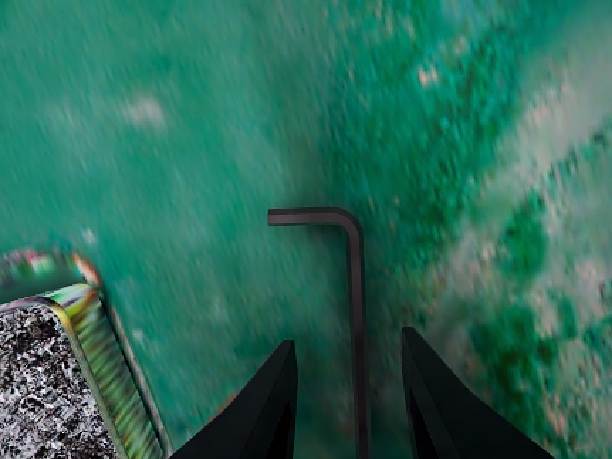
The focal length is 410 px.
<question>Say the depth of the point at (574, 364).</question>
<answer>13 cm</answer>
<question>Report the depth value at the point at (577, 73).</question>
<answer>11 cm</answer>
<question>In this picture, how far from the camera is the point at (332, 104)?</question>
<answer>12 cm</answer>
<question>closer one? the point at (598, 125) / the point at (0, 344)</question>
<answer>the point at (598, 125)</answer>
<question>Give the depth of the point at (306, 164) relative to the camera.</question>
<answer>12 cm</answer>
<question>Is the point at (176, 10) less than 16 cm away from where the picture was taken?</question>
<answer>yes</answer>
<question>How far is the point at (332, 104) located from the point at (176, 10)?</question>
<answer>5 cm</answer>
